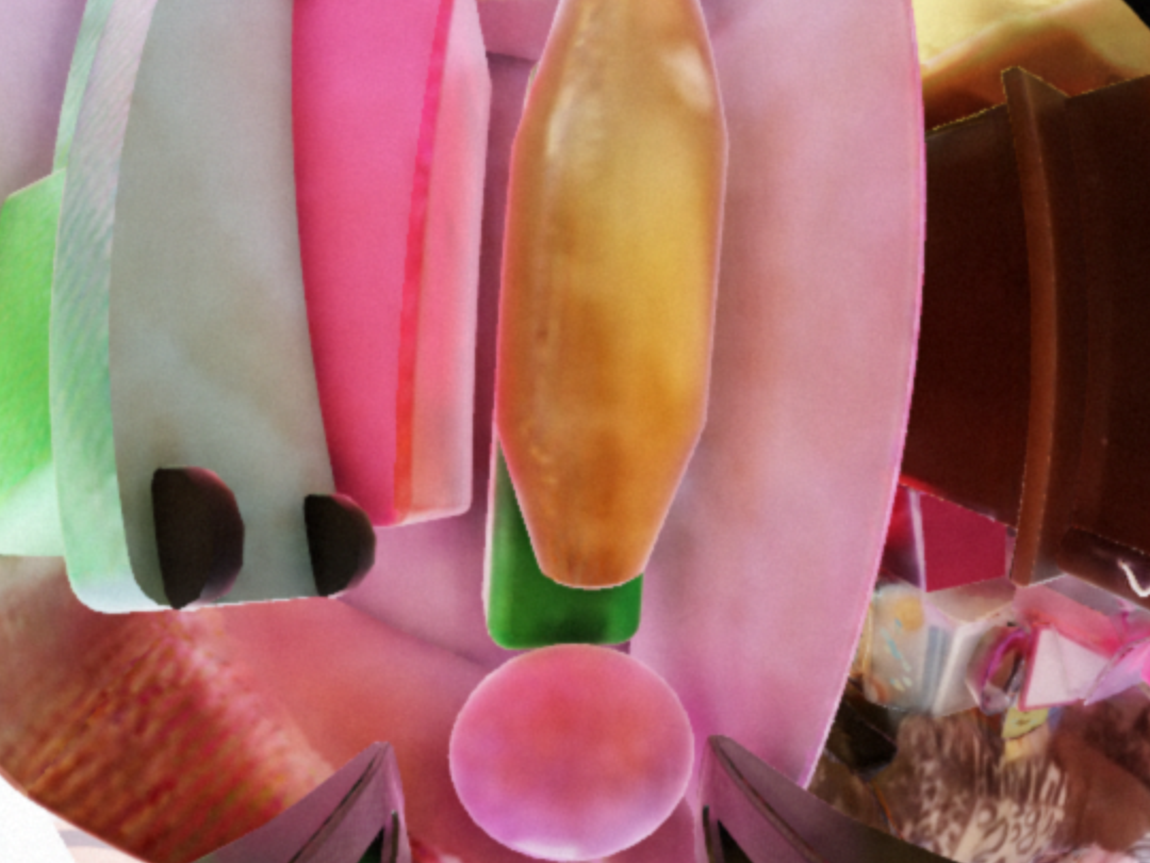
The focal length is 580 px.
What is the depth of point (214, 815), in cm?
7.6
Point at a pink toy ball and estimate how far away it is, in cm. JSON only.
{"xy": [605, 766], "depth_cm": 9.2}
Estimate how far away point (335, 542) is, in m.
0.072
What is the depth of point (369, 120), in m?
0.077
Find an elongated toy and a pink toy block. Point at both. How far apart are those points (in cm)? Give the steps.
Elongated toy: pixel (620, 120), depth ≈ 7.1 cm
Pink toy block: pixel (382, 361), depth ≈ 8.2 cm
Gap across the image ≈ 4.9 cm
Depth gap = 8.2 − 7.1 = 1.1 cm
Straight-line distance = √(gap across the image² + depth gap²) = √(4.9² + 1.1²) = 5.0 cm
